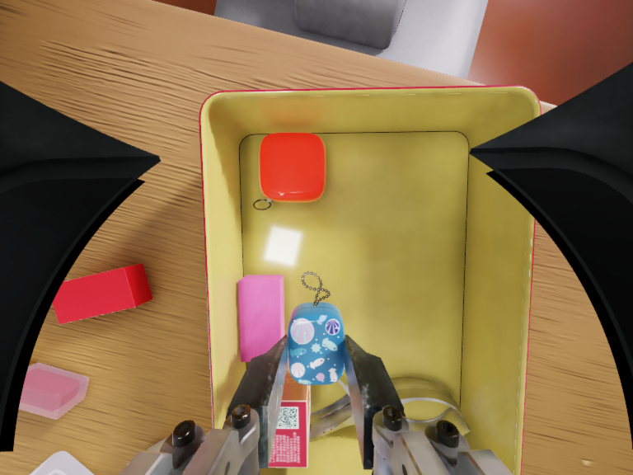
Operator: In this image, which is closer: the small blue keychain box located at 313,341 or the red block located at 133,280?
Robot: The small blue keychain box
Operator: whats closer to the camera the spot at 316,39 or the red rounded square case located at 286,176
Robot: The red rounded square case located at 286,176
Operator: The spot at 445,261 vs the spot at 492,231, which is nearer the lens?
Robot: The spot at 492,231
Operator: How far into the scene is the spot at 521,284, counting from the camera?
Robot: 12.7 cm
